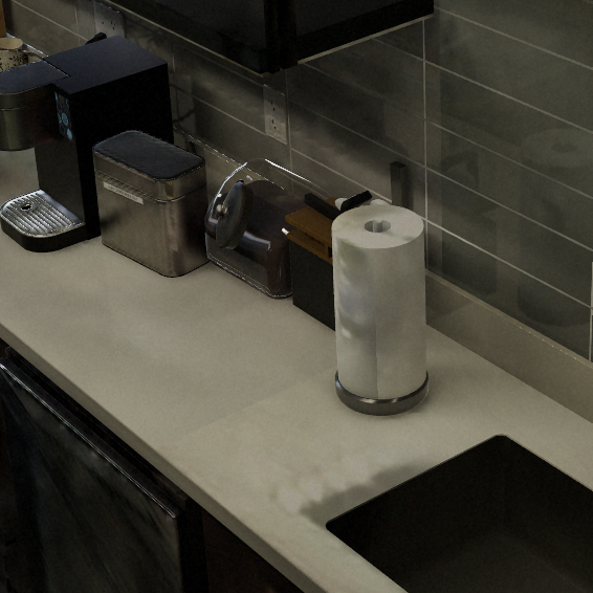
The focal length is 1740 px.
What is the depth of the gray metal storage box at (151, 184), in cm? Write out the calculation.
True size ≈ 29.0 cm
Edges: (146, 133), (160, 275)
Size in pixels = √((160 − 146)² + (275 − 133)²) = 143 px
Depth = focal length × true size ÷ size in pixels = 1740 × 29.0 ÷ 143 = 352.9 cm
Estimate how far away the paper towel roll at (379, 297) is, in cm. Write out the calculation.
True size ≈ 32.6 cm
Edges: (377, 204), (382, 399)
Size in pixels = √((382 − 377)² + (399 − 204)²) = 195 px
Depth = focal length × true size ÷ size in pixels = 1740 × 32.6 ÷ 195 = 290.9 cm
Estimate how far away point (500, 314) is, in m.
2.988
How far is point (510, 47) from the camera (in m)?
2.750
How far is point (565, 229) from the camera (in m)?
2.787
